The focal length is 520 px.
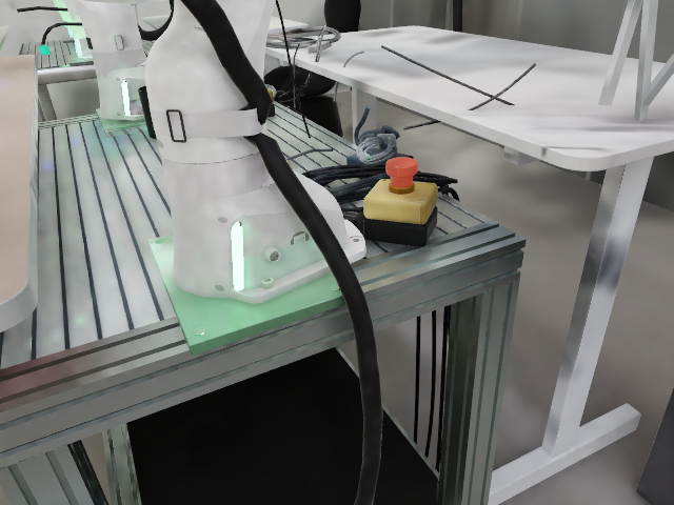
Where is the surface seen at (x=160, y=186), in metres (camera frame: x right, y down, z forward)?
(-0.292, -0.109, 0.861)

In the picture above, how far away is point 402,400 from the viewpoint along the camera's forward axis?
142.4 centimetres

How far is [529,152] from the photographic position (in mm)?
664

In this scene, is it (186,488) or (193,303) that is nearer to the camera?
(193,303)

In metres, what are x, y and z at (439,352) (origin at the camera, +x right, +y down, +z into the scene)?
(0.314, 0.307, 1.586)

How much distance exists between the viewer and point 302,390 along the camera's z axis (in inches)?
43.22

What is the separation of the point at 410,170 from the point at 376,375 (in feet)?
0.782

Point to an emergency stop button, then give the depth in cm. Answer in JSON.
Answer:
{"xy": [395, 213], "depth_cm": 62.0}

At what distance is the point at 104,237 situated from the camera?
27.89 inches

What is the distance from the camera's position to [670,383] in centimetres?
143.8

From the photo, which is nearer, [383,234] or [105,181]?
[383,234]

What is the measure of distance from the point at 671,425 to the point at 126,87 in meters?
1.336

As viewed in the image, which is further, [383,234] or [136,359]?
[383,234]

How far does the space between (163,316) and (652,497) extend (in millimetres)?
1136

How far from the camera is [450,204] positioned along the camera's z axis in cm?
74.5

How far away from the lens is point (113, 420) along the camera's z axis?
0.486m

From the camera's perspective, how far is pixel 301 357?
0.559m

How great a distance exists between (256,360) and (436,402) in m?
0.994
